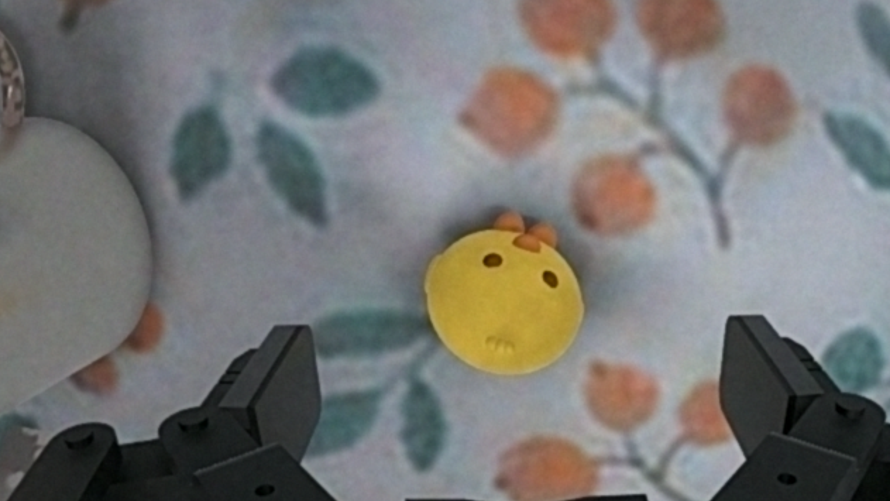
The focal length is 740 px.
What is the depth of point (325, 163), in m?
0.178
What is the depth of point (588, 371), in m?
0.198
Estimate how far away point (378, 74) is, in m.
0.170
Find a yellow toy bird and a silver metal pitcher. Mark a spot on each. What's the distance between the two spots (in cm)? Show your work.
Yellow toy bird: at (514, 284), depth: about 15.7 cm
Silver metal pitcher: at (62, 260), depth: about 14.8 cm
Offset in the image plane: about 10.3 cm
Depth offset = 15.7 - 14.8 = 0.9 cm
Distance = sqrt(offset in the image plane^2 + depth offset^2) = sqrt(10.3^2 + 0.9^2) = 10.3 cm
